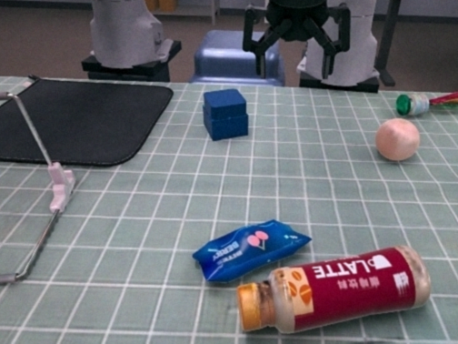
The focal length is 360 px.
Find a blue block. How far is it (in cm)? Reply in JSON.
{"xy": [231, 108], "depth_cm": 57.9}
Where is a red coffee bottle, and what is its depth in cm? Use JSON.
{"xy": [398, 275], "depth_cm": 32.2}
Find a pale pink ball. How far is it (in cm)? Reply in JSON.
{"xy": [396, 132], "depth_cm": 53.3}
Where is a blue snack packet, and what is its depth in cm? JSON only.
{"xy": [272, 242], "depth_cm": 38.3}
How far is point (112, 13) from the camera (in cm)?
76.2
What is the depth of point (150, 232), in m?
0.426
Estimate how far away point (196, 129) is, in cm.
62.8
